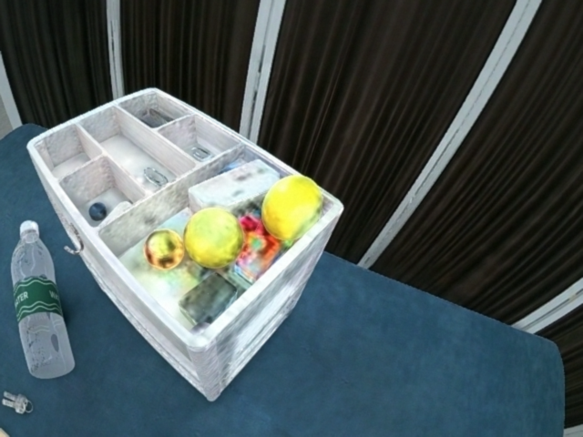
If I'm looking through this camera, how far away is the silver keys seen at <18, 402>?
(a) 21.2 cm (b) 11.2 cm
a
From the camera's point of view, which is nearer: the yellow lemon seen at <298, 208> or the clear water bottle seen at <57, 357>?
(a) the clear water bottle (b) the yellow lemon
b
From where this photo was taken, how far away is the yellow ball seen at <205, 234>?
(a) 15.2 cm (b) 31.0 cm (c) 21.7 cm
a
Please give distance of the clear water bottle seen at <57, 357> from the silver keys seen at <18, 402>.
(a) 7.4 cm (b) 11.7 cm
b
